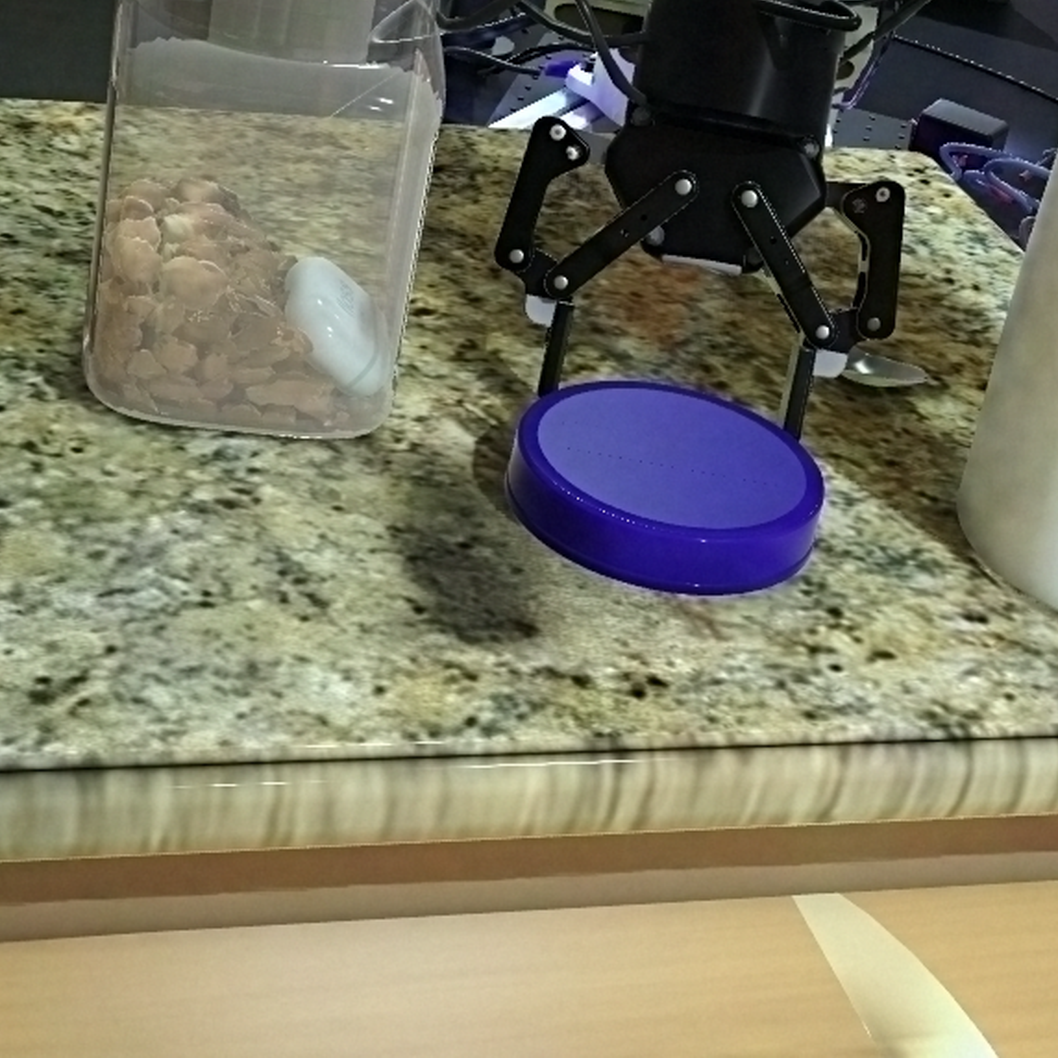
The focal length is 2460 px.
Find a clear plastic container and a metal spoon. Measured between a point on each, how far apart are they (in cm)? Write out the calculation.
Clear plastic container: at (269, 180), depth ~ 82.6 cm
Metal spoon: at (873, 370), depth ~ 101.9 cm
Gap across the image ~ 23.4 cm
Depth gap = 101.9 - 82.6 = 19.3 cm
Distance = sqrt(gap across the image**2 + depth gap**2) = sqrt(23.4**2 + 19.3**2) = 30.3 cm
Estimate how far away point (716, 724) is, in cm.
78.1
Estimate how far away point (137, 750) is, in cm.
71.5
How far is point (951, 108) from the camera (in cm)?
193.0
